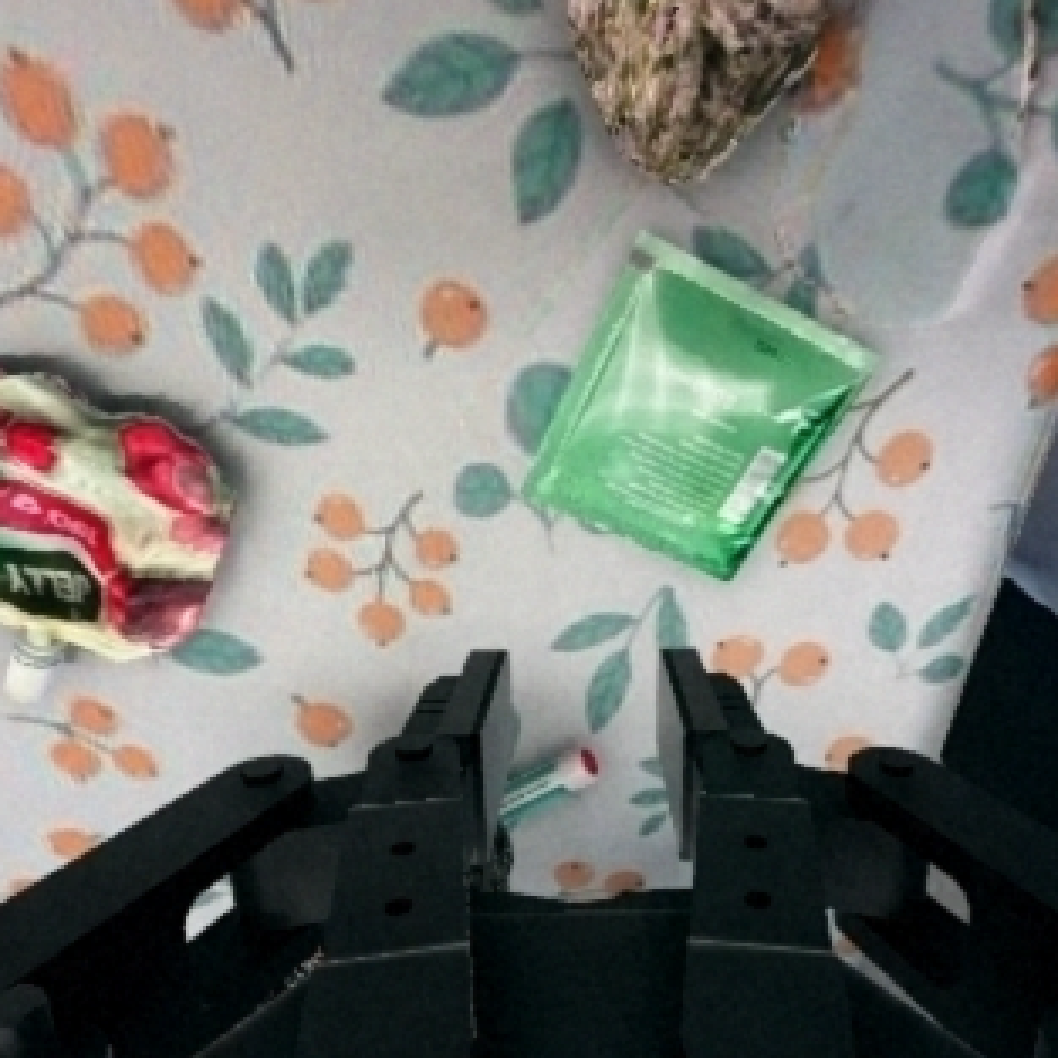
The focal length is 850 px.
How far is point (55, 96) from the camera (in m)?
0.24
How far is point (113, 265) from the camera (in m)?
0.26
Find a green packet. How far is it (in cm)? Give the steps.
Position in the image: (718, 458)
Endpoints: (636, 543), (761, 294)
Span in the image = sqrt((761 - 636)**2 + (543 - 294)**2) = 279 px
Physical span ~ 9.9 cm
Distance from the camera = focal length * physical span / span in the image = 850 * 9.9 / 279 = 30.2 cm
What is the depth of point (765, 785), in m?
0.10
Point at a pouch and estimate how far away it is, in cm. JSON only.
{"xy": [150, 508], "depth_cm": 27.5}
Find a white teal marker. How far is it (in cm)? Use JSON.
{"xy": [518, 799], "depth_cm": 38.4}
